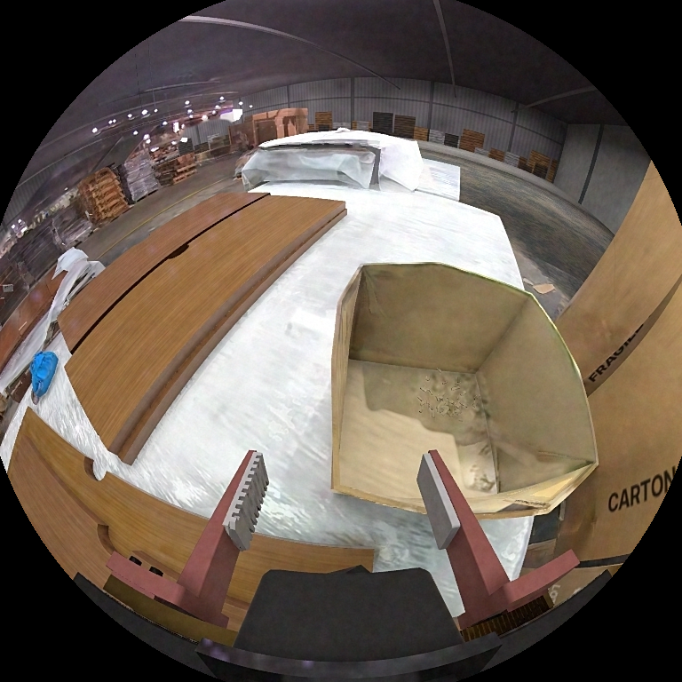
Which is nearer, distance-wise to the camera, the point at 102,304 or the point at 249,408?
the point at 249,408

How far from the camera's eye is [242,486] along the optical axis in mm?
77

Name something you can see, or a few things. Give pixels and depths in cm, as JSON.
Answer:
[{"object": "wooden board", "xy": [130, 452], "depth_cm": 25.0}, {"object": "brown wooden panel", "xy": [175, 305], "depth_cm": 40.5}, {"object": "open cardboard box", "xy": [502, 412], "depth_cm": 27.3}]

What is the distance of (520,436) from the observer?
0.740 feet

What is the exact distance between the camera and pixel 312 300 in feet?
1.557

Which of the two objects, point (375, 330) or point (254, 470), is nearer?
point (254, 470)

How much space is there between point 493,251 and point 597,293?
42.94 inches

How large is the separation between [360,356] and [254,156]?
1.271m

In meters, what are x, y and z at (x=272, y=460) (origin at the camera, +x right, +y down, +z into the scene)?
(-0.088, 0.154, 0.285)

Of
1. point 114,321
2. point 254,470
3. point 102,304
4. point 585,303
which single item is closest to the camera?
point 254,470

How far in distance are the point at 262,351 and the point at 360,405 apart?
0.184 meters

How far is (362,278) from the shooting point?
25.4cm

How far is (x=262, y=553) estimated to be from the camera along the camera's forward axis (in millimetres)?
189

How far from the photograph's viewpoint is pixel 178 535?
18.7 cm

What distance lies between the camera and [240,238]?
1.844 feet

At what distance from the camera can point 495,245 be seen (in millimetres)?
664

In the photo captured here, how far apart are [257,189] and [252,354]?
1041 mm

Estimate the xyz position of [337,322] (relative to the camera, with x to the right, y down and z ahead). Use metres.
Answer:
(-0.003, -0.014, 0.187)
